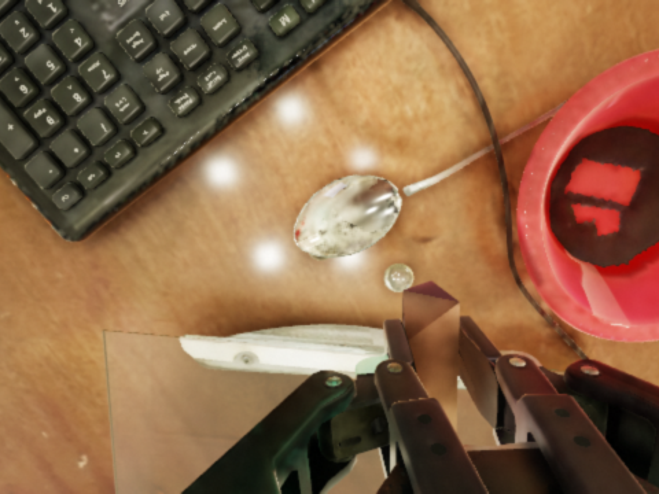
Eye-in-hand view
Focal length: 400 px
The segment joining the surface at [444, 163] and the surface at [633, 346] has a length of 0.181 metres.
Out of the surface at [363, 13] and the silver spoon @ [343, 209], the one further from the camera is the silver spoon @ [343, 209].
The estimated depth of the surface at [444, 163] from the camera is 0.235 metres.
From the viewpoint of this photo, the red bowl @ [648, 214] is 0.232 metres away.
As the crow flies, the red bowl @ [648, 214] to the silver spoon @ [343, 209] is 0.186 metres.
Between the surface at [408, 222] and the surface at [368, 229], the distance is 0.026 metres.
The camera sees the surface at [368, 229] at a depth of 0.240 metres.
